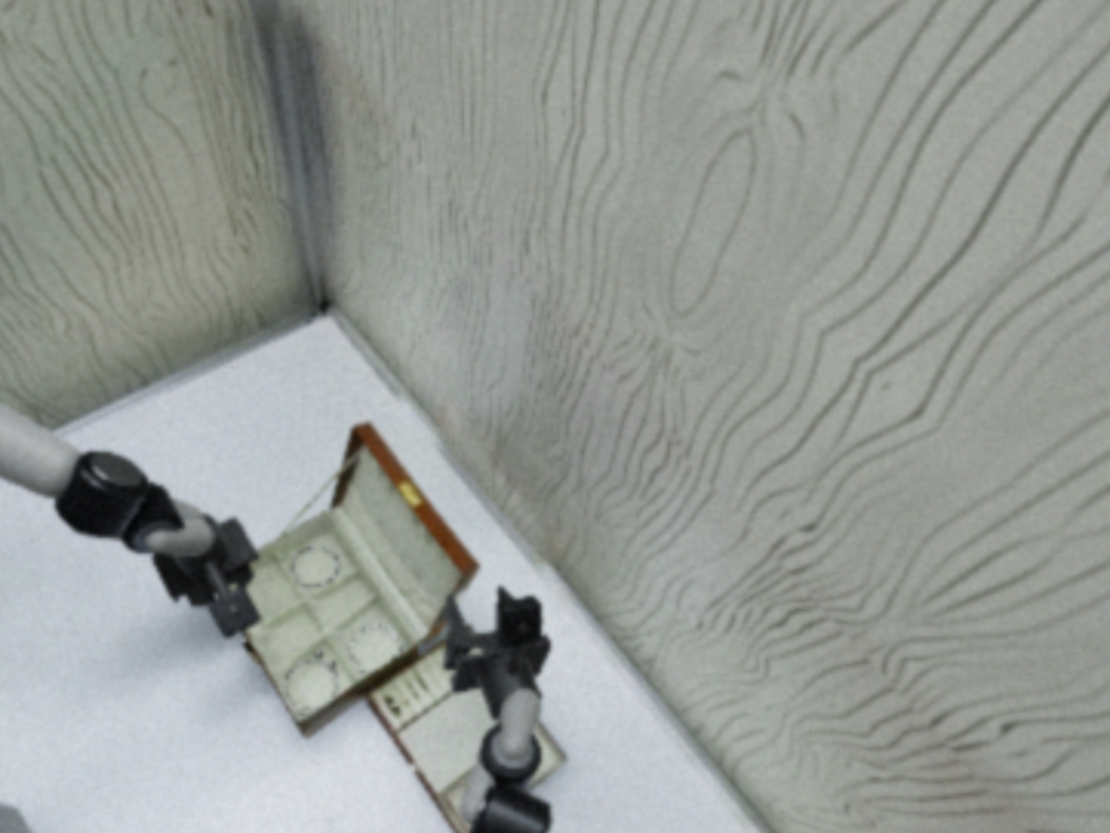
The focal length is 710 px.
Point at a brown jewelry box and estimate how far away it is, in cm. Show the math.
Location: (404, 588)
Edge pixels: (292, 520), (403, 666)
Apparent span = sqrt((403 - 292)**2 + (666 - 520)**2) = 183 px
Physical span ~ 25.0 cm
Distance from the camera = focal length * physical span / apparent span = 710 * 25.0 / 183 = 97.0 cm
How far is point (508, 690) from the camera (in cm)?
70.9
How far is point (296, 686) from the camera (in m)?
0.92
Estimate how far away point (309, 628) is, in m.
0.96
